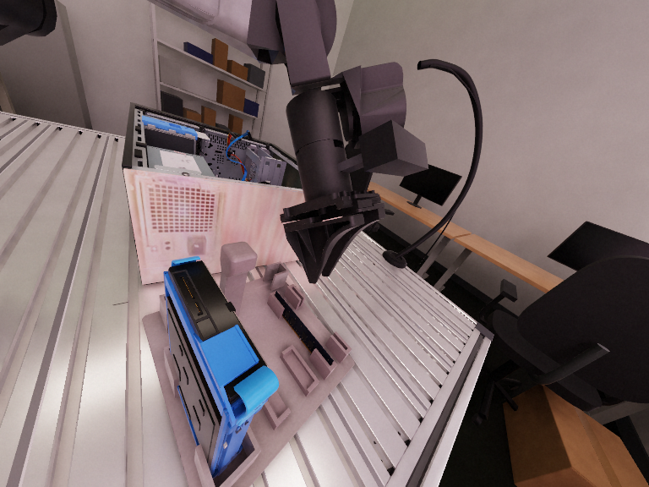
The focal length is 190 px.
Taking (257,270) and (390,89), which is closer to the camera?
(390,89)

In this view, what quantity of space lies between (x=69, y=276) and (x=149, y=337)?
15.3 cm

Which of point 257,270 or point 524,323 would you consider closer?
point 257,270

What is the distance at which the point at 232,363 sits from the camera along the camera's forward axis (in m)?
0.100

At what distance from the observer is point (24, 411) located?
158 mm

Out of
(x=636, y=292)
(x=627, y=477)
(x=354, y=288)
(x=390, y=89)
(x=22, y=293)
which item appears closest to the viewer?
(x=390, y=89)

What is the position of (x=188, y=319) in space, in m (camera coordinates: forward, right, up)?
(0.119, -0.085, -0.048)

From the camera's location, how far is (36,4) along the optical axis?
0.163 meters

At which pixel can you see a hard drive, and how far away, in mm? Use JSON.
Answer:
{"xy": [199, 339], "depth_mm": 106}

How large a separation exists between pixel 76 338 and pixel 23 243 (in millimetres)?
196

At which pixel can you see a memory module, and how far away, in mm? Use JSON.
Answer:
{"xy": [293, 319], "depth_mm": 289}

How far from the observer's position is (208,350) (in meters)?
0.101

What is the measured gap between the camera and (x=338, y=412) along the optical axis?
0.234 meters

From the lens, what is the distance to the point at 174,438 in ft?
0.571

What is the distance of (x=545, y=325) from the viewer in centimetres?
90.4

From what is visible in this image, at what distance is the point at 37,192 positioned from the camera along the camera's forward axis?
1.158ft

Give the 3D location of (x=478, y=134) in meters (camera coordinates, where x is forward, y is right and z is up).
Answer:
(0.493, 0.401, 0.284)

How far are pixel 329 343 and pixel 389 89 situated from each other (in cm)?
32.8

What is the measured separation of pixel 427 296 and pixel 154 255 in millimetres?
600
